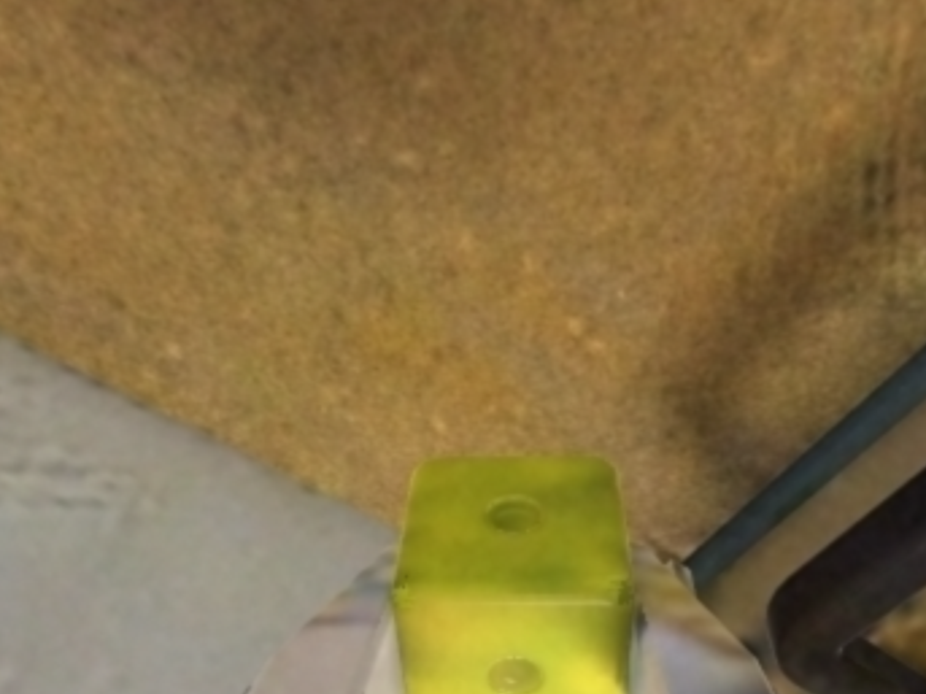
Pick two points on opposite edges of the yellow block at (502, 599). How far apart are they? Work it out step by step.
Physical size ≈ 3.4 cm
Opposite edges: (392, 599), (634, 599)
Apparent size = 634 − 392 = 242 px
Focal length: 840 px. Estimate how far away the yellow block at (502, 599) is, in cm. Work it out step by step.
Distance = focal length × physical size / apparent size = 840 × 3.4 / 242 = 11.8 cm
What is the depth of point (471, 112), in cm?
32.9
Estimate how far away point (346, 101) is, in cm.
32.7
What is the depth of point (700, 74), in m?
0.321
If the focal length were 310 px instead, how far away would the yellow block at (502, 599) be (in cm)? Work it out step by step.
Distance = focal length × physical size / apparent size = 310 × 3.4 / 242 = 4.4 cm
